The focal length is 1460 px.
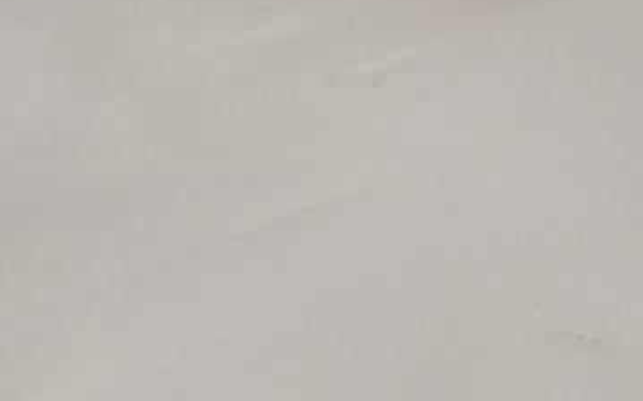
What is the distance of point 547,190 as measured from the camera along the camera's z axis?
1.217ft

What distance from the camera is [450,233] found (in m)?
0.36

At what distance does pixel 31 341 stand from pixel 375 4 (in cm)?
14.7

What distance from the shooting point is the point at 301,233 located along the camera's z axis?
35.3 centimetres

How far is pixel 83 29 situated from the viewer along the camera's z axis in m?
0.39

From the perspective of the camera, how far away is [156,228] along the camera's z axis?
1.145 ft

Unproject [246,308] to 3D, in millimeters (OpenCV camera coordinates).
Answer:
(-17, 25, 336)

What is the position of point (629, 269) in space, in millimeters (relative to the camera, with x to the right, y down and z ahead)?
(76, 17, 356)

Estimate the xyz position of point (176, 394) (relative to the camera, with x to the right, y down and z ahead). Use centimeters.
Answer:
(-3.1, 4.2, 31.8)

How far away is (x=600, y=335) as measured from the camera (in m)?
0.34

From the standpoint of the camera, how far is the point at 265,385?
322mm

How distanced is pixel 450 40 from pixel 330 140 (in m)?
0.05

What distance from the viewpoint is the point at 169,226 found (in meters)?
0.35

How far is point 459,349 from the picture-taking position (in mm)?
334
